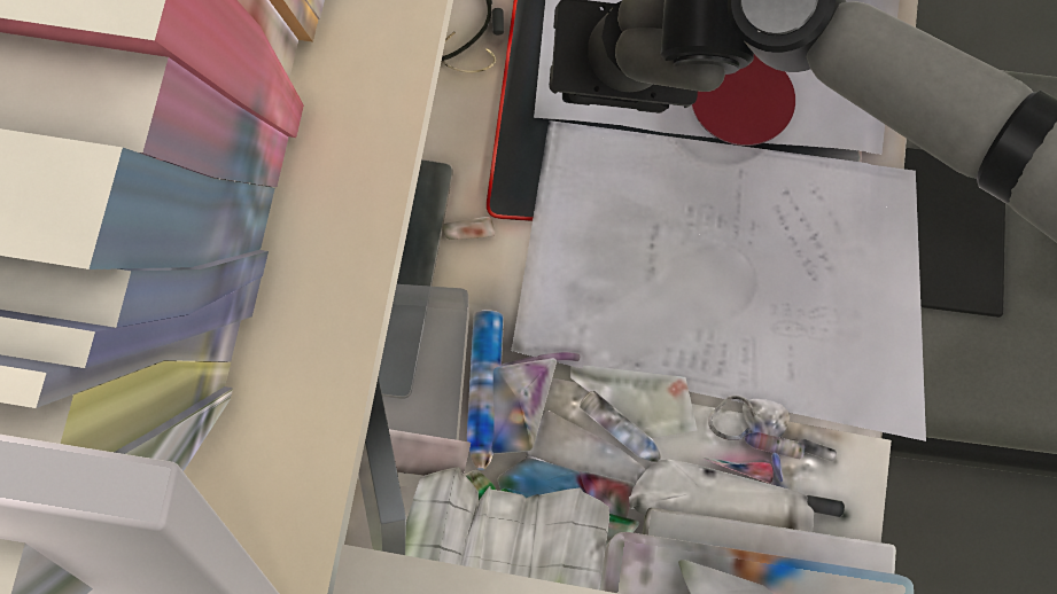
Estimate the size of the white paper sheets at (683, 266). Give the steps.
True span ≈ 31.5 cm
Edge pixels: (529, 242), (920, 305)
Span in the image = √((920 − 529)² + (305 − 242)²) = 396 px
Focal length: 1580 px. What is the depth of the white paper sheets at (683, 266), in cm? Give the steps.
Distance from the camera = focal length × true span / span in the image = 1580 × 31.5 / 396 = 125.7 cm
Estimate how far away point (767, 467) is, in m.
1.198
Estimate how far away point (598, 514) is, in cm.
112.4
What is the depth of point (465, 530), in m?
1.106
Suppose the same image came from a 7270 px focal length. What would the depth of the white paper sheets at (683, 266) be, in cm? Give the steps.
Distance from the camera = focal length × true span / span in the image = 7270 × 31.5 / 396 = 578.3 cm
